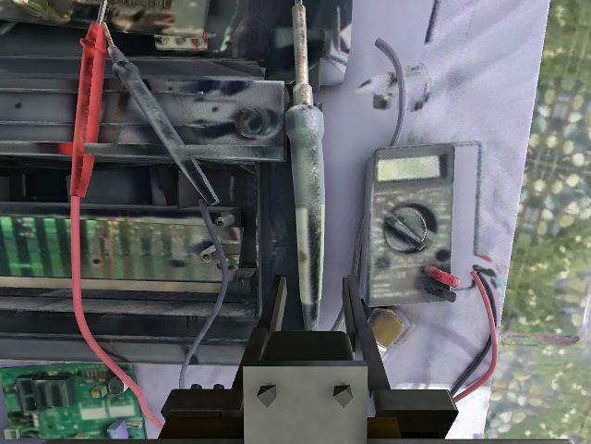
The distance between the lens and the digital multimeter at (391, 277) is 183 mm.
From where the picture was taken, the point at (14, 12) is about 197 mm away.
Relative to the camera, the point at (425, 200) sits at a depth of 175 mm.
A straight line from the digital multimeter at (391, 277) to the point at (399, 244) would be 29 mm long.
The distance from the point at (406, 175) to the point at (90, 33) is 224 mm.
